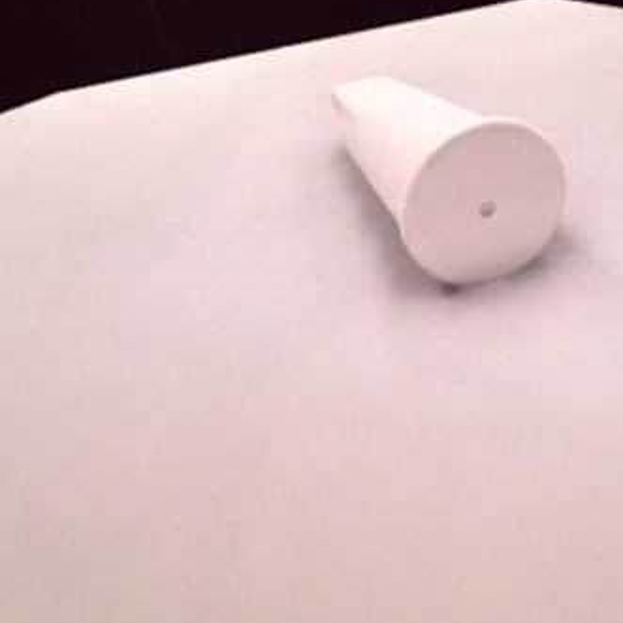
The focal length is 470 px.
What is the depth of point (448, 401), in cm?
5.6
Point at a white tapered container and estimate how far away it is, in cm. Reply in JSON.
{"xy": [471, 187], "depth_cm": 6.6}
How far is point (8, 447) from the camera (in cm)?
6.3
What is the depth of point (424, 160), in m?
0.06
